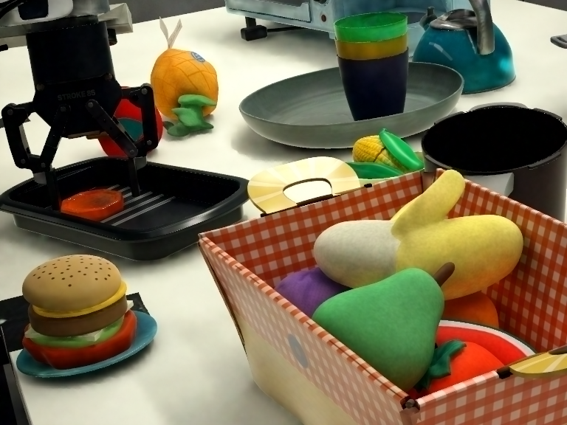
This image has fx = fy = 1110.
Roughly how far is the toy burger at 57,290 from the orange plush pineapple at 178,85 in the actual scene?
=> 58.4 cm
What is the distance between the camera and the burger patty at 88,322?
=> 75.4 cm
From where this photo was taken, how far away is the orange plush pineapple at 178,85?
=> 129.7 cm
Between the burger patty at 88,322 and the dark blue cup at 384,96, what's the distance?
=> 50.9 cm
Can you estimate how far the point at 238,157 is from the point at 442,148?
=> 32.7 cm
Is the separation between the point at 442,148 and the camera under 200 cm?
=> yep
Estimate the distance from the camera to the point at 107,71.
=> 102.7 cm
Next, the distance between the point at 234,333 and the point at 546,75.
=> 69.1 cm
